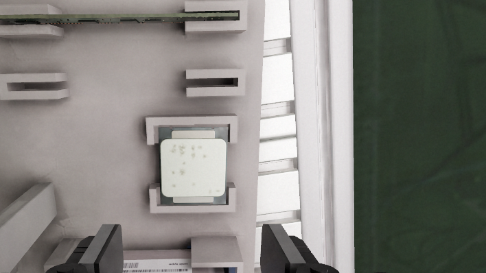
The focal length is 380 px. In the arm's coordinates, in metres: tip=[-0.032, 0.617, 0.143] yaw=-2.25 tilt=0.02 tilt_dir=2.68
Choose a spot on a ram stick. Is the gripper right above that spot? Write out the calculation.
Ram stick: at (95, 17)
Spot straight below the gripper: (190, 178)
Error right in the picture ≈ -0.052 m
Error up in the picture ≈ 0.097 m
Picture right, in the arm's axes = (cos(yaw), sin(yaw)) = (cos(-2.25), sin(-2.25)) = (-0.628, -0.778)
Picture up, in the arm's axes = (-sin(yaw), cos(yaw)) = (0.778, -0.628)
Move = error right × picture right + error up × picture up = -0.052 × (-0.628, -0.778) + 0.097 × (0.778, -0.628) = (0.108, -0.020) m
New position = tip + move = (-0.032, 0.617) + (0.108, -0.020) = (0.076, 0.597) m
Length of the move = √(0.108² + (-0.020)²) = 0.110 m
Lined up (within 0.02 m)? 0.110 ≥ 0.02, so no
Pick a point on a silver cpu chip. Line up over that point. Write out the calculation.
Silver cpu chip: at (192, 167)
Spot straight below the gripper: (190, 178)
Error right in the picture ≈ 0.001 m
Error up in the picture ≈ 0.008 m
Picture right, in the arm's axes = (cos(yaw), sin(yaw)) = (cos(-2.25), sin(-2.25)) = (-0.628, -0.778)
Picture up, in the arm's axes = (-sin(yaw), cos(yaw)) = (0.778, -0.628)
Move = error right × picture right + error up × picture up = 0.001 × (-0.628, -0.778) + 0.008 × (0.778, -0.628) = (0.006, -0.006) m
New position = tip + move = (-0.032, 0.617) + (0.006, -0.006) = (-0.026, 0.611) m
Length of the move = √(0.006² + (-0.006)²) = 0.008 m
Lined up before the move (within 0.02 m)? 0.008 < 0.02, so yes
